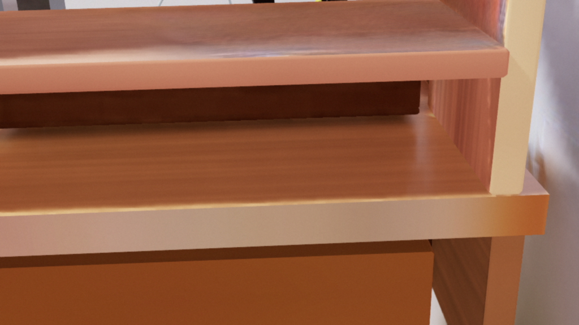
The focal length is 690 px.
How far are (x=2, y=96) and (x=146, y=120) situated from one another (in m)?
0.084

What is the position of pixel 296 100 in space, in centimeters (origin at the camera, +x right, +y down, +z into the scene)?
(0.4, -3.7, 41.2)

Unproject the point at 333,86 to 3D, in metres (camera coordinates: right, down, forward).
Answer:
(0.026, -0.045, 0.409)

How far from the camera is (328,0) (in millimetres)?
424

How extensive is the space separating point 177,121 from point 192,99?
17 millimetres

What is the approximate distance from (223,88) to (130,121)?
0.194ft

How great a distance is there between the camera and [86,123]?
0.413m

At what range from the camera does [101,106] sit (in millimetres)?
409

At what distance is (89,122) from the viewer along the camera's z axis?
1.354ft

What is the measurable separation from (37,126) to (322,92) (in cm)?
17.2

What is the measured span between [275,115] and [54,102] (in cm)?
13.1

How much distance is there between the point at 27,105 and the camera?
40.7 centimetres

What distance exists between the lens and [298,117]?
41.6 centimetres

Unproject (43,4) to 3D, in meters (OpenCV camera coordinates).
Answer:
(-0.349, -0.225, 0.976)

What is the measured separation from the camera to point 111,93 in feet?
1.333

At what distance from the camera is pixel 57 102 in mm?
407

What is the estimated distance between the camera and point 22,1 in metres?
0.974
